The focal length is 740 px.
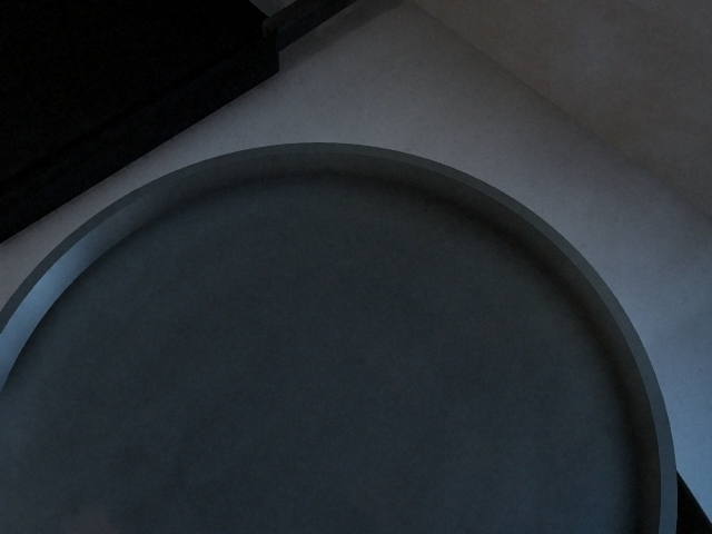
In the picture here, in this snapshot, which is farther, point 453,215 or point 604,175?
point 604,175

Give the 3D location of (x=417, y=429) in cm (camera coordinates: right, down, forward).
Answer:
(0.7, 1.8, 8.2)

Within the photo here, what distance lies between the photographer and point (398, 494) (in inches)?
3.08

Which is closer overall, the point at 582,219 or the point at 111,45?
the point at 582,219

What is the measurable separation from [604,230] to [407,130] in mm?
113

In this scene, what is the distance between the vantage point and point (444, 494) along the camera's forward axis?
0.078 m

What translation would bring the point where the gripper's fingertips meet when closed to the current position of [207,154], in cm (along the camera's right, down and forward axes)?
(-7.2, -8.5, 27.4)

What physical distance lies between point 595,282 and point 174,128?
329mm

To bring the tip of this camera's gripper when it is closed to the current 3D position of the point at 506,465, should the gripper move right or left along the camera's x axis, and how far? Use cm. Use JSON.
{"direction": "right", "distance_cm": 2.1}

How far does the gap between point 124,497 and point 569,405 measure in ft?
0.161

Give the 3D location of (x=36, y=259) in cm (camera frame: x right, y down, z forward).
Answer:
(-15.2, -0.3, 35.4)

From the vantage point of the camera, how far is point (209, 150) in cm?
38.7

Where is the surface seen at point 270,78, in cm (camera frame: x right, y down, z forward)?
(-4.7, -10.5, 41.3)

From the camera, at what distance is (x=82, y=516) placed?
77 millimetres

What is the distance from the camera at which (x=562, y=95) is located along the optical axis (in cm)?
39.3

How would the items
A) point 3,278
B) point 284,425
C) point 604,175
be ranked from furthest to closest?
point 604,175 > point 3,278 > point 284,425

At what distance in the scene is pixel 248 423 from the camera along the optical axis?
8.2 centimetres

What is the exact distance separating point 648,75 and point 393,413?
0.308 metres

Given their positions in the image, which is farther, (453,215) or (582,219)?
(582,219)

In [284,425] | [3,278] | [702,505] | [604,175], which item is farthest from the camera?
[604,175]

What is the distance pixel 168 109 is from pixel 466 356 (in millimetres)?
316

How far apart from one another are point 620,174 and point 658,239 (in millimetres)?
41

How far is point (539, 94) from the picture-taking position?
0.406m

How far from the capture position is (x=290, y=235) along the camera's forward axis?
0.095m

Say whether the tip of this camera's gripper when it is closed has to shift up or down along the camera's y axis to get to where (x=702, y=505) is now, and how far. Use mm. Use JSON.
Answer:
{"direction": "down", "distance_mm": 68}

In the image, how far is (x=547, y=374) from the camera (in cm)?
8.5

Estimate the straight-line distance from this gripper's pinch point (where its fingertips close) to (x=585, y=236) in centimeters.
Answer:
27.6
